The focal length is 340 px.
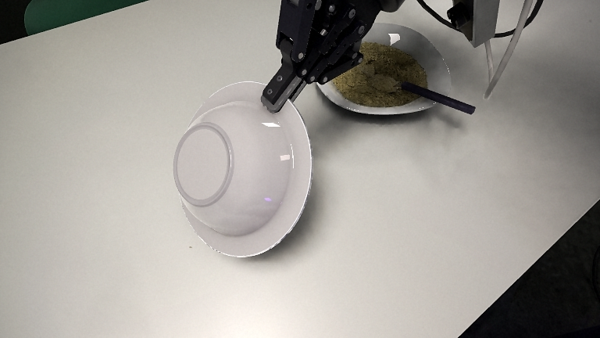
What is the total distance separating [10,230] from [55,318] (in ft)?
0.422

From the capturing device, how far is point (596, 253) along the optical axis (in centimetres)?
118.7

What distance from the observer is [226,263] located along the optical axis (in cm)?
38.2

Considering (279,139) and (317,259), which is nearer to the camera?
(279,139)

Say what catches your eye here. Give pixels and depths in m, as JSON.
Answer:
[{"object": "white bowl", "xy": [223, 197], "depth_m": 0.273}, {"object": "spoon", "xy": [469, 110], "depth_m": 0.446}, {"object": "white dish", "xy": [391, 32], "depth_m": 0.579}]

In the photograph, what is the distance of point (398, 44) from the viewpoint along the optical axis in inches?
22.79

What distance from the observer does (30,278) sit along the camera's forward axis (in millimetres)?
363

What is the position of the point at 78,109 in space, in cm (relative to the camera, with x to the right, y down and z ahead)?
(-32.7, -8.8, 49.8)

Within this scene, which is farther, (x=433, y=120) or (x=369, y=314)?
(x=433, y=120)

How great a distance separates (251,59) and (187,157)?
33.3 centimetres

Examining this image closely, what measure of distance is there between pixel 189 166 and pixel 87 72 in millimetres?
380

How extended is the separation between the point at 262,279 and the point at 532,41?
66.1cm

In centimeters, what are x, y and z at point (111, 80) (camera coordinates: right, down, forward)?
(-29.8, -13.9, 53.2)

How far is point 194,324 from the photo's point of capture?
1.134 ft

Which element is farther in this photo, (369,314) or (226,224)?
(369,314)

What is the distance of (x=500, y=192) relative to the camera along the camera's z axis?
0.449 metres

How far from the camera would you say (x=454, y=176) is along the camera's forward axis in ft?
1.512

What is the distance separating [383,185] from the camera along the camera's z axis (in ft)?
1.468
